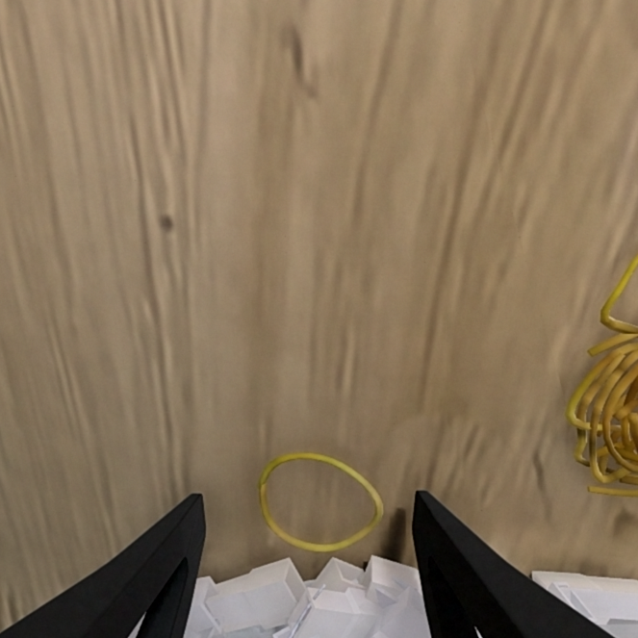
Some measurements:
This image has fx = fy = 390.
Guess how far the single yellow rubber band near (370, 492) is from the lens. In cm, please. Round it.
about 11 cm
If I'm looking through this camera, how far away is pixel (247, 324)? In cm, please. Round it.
about 10 cm
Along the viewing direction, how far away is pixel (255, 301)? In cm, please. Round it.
about 9 cm
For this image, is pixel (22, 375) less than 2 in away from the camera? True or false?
false
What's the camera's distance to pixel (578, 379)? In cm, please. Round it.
about 10 cm
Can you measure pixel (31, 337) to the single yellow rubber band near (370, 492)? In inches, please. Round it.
about 4 in
